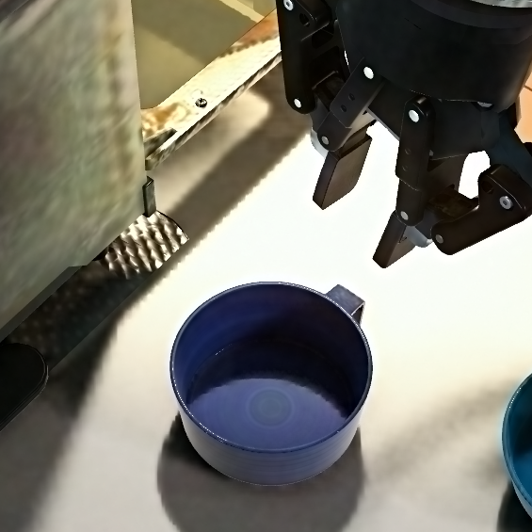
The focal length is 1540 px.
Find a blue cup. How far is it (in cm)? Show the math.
Location: (285, 395)
Endpoints: (271, 280), (271, 485)
Size in pixels = 485 - 280 = 205 px
True size ~ 11.3 cm
Distance = focal length * true size / size in pixels = 1540 * 11.3 / 205 = 84.9 cm
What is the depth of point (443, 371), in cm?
87.4
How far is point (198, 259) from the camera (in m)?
0.922
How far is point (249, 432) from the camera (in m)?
0.849
